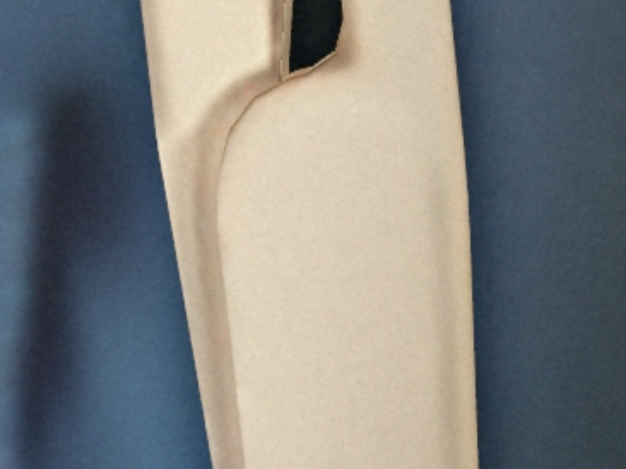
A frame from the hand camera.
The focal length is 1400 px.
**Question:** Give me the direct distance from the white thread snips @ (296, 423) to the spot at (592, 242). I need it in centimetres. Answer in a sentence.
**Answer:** The straight-line distance between the white thread snips @ (296, 423) and the spot at (592, 242) is 2.6 centimetres.

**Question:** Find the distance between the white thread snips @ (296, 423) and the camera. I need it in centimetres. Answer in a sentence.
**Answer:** The distance from the camera to the white thread snips @ (296, 423) is 10.0 centimetres.

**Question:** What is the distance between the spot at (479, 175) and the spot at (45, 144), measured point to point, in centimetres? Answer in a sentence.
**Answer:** The spot at (479, 175) and the spot at (45, 144) are 3.3 centimetres apart.

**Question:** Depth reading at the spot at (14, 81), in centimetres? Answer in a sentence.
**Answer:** The estimated depth of the spot at (14, 81) from the camera is 10.7 centimetres.

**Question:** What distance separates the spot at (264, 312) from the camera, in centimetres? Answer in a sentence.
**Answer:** The camera sees the spot at (264, 312) at a depth of 9.9 centimetres.

